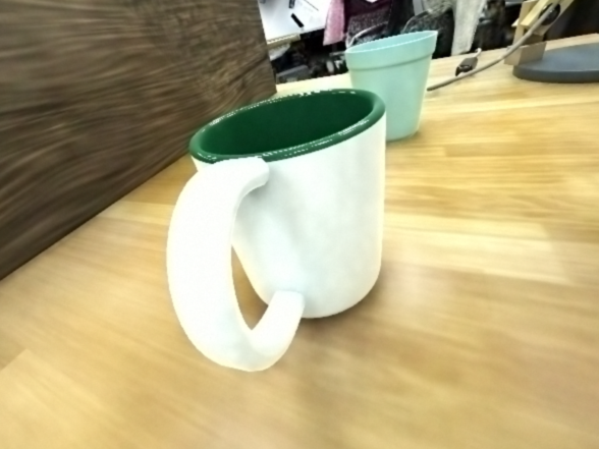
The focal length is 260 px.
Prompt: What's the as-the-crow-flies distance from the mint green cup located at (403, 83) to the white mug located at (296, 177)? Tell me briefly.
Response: ~19.7 cm

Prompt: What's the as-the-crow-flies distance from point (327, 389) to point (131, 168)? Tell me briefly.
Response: ~28.8 cm

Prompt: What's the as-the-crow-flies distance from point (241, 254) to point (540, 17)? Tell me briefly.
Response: ~42.5 cm

